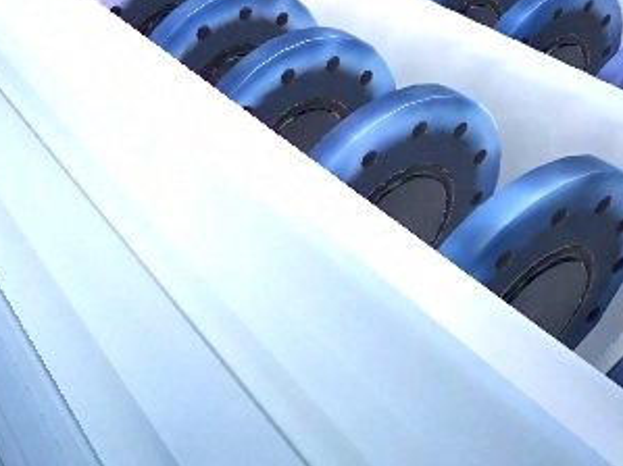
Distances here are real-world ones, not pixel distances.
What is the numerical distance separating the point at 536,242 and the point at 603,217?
0.012 m

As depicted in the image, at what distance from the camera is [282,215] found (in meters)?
0.082

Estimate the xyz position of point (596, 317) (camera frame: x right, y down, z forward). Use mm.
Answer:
(38, 11, 120)

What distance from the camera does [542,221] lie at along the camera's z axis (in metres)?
0.095

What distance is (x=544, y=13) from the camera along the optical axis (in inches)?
5.93

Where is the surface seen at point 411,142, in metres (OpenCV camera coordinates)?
(0.013, -0.012, 0.109)

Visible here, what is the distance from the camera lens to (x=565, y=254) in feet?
0.337

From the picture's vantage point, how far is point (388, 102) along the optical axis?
0.346 ft

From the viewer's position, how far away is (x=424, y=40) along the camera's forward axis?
137mm

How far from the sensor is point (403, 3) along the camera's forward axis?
14.6 cm

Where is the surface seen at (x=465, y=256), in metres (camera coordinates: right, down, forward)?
(0.016, 0.002, 0.092)

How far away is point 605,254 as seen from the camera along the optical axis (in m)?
0.111

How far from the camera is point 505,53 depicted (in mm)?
133
